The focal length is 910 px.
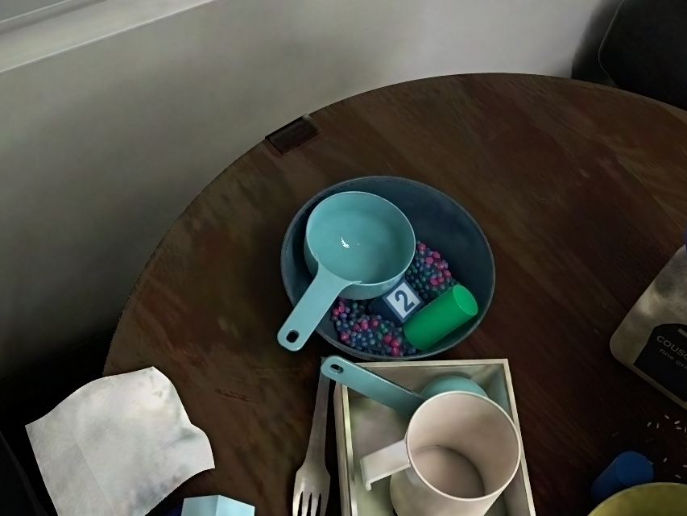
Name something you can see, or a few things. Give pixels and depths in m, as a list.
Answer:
- white napkin (133, 427): 0.706 m
- teal scoop (370, 382): 0.675 m
- beige cup (481, 474): 0.705 m
- gravel (370, 338): 0.752 m
- teal measuring cup (363, 225): 0.789 m
- number block (403, 297): 0.750 m

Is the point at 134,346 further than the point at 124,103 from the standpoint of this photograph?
No

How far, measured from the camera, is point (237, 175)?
0.852 m

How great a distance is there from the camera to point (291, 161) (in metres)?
0.865

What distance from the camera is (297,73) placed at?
4.862ft

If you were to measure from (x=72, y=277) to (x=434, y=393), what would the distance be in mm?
1061

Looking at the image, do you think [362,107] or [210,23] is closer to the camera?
[362,107]

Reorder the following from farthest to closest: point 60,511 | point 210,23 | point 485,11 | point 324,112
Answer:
point 485,11, point 210,23, point 324,112, point 60,511

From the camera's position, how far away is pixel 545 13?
1.746 m

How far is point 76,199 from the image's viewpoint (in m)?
1.434

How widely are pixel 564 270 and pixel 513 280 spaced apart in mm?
50

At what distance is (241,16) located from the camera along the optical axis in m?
1.307

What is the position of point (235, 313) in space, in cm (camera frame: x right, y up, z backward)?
(-9.2, -4.7, -77.5)

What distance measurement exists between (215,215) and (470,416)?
1.005 feet

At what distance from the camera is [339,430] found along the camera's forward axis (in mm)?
695

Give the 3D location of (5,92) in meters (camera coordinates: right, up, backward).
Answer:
(-0.438, 0.214, -1.186)

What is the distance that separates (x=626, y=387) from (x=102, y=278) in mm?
1114

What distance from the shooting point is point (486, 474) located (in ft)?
2.271
